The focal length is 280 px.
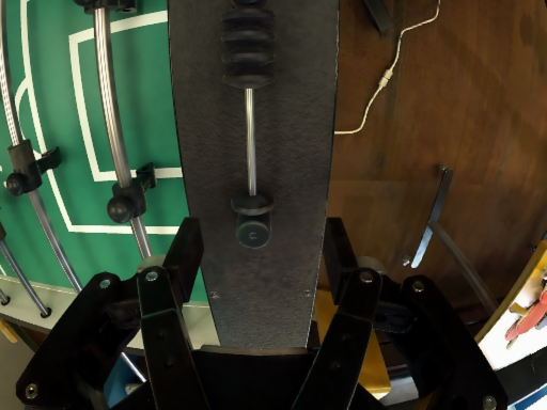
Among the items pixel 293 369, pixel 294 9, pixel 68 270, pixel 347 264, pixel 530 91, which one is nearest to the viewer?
pixel 293 369

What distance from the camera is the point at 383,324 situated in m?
0.090

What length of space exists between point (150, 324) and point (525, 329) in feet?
3.384

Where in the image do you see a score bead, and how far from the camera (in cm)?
(265, 205), 18.9 cm

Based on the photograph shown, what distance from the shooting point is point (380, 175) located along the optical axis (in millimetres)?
1153

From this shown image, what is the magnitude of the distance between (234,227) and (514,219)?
76.47 inches

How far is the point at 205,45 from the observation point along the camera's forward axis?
0.159 meters

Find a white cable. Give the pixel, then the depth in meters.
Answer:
(389, 75), 0.910 meters

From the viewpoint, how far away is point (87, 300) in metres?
0.076

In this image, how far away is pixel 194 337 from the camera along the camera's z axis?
38.9cm

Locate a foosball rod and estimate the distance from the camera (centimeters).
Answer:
[135, 204], 25.1 centimeters

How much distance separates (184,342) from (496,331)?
0.936 meters

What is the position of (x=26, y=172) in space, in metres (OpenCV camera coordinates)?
(-0.286, -0.038, 0.227)

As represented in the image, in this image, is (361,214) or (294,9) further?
(361,214)

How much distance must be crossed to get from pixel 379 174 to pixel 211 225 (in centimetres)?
106.7

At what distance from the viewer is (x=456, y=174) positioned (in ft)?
3.783

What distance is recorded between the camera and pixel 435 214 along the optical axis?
3.747 feet

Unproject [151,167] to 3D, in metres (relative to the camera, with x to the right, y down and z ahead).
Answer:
(-0.145, -0.045, 0.303)

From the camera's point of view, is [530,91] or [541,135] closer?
[530,91]

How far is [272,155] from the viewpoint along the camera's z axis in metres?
0.202
